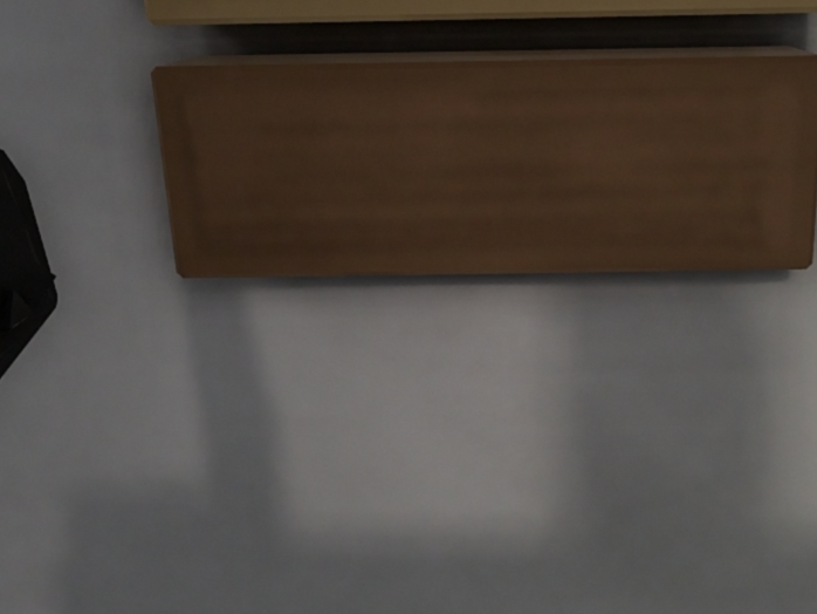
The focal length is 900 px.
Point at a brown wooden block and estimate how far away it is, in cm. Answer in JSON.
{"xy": [551, 190], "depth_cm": 9.1}
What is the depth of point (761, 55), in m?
0.089
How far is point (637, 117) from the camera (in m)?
0.089
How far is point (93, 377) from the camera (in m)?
0.112
